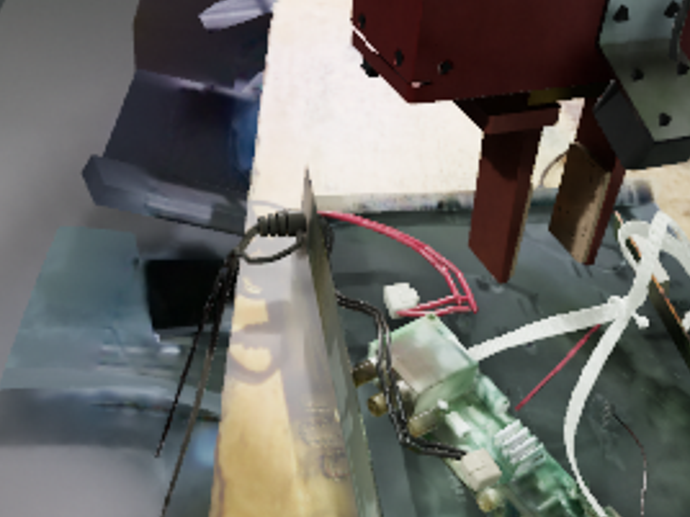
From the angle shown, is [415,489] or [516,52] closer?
[516,52]

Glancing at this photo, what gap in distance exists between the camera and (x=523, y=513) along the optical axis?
343mm

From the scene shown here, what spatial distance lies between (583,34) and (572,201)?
0.086 metres

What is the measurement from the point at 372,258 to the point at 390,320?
4.3 centimetres

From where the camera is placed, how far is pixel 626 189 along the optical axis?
1.713ft

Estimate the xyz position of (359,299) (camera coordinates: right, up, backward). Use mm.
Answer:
(8, -20, -453)

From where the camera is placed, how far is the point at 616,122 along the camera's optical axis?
255mm

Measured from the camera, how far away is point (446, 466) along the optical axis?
0.389 meters

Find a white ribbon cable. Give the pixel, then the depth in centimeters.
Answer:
(652, 253), 38.2 centimeters

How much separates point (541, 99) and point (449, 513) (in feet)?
0.615

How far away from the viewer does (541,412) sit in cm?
41.5

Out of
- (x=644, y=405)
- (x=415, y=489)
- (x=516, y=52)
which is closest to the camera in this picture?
(x=516, y=52)

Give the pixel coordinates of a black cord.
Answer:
(297, 222)

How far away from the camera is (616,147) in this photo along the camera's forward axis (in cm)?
25.6

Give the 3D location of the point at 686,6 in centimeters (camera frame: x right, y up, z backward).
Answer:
(9.5, 7.0, -24.6)

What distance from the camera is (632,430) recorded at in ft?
1.355

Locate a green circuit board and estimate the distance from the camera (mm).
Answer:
(456, 394), 410 mm

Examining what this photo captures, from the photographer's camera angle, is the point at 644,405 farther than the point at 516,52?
Yes

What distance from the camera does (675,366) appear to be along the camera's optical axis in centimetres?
44.3

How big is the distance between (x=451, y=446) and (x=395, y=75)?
0.189m
